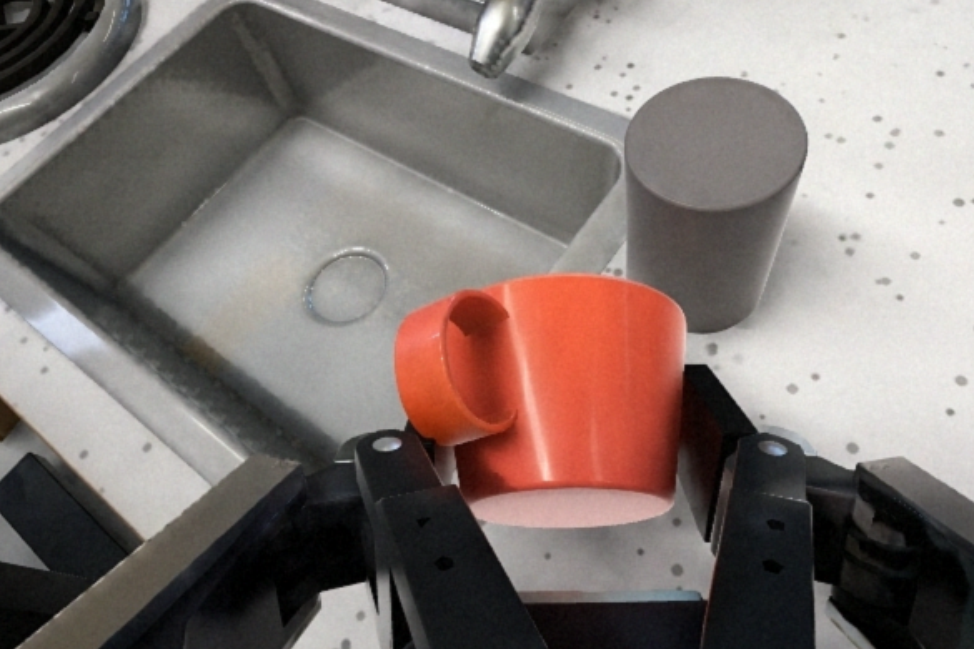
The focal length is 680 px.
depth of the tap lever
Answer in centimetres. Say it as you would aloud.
twenty-four centimetres

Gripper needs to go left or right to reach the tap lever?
left

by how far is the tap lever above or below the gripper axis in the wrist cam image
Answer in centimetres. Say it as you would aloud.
up ten centimetres

